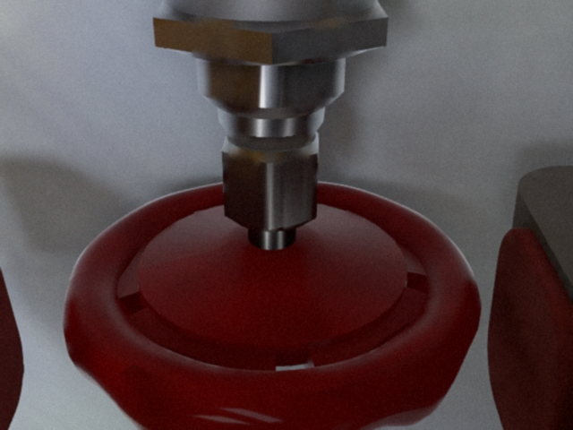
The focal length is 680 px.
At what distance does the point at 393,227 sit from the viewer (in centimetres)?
11.6

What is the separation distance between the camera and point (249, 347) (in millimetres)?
87

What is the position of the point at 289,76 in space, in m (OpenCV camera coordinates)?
(0.000, -0.017, 0.082)

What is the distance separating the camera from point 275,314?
0.298 ft

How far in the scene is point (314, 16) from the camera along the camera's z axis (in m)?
0.076

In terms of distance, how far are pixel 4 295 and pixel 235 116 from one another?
50mm

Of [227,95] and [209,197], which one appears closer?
[227,95]

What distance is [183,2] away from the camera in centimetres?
7.8

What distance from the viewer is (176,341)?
90 mm

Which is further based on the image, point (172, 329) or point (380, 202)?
point (380, 202)

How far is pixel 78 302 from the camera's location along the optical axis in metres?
0.095

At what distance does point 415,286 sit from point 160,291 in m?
0.039

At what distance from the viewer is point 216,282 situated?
0.096 metres

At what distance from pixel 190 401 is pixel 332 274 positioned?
2.9 centimetres

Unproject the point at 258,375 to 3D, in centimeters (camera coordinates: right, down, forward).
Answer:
(-0.3, 1.9, 8.1)

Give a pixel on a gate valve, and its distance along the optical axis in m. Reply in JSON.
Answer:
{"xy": [381, 288], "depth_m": 0.097}
